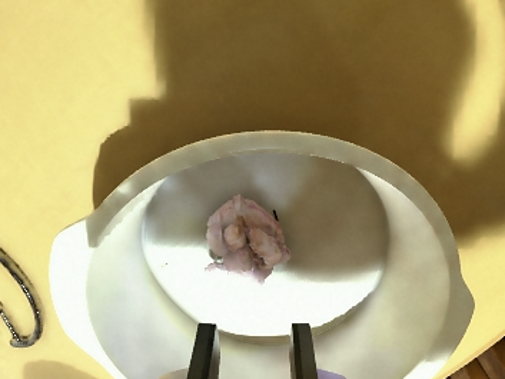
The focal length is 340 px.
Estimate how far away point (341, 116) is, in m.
0.215
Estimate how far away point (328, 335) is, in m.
0.253
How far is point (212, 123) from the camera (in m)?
0.215
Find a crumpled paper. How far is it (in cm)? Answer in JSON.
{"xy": [252, 233], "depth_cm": 19.8}
